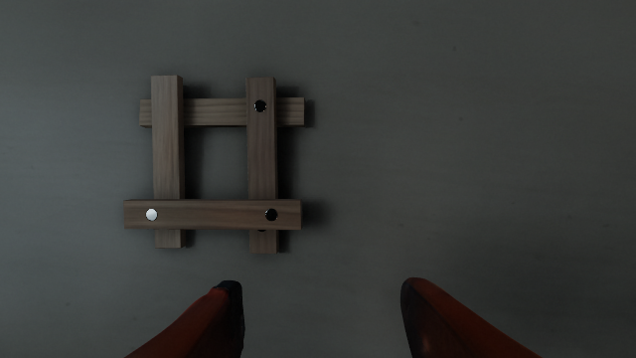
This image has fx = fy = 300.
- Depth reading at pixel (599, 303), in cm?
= 17.9
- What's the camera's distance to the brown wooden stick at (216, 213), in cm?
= 18.0
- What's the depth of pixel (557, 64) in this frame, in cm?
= 18.8
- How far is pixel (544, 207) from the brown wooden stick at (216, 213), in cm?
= 20.0
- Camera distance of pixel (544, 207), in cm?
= 18.4
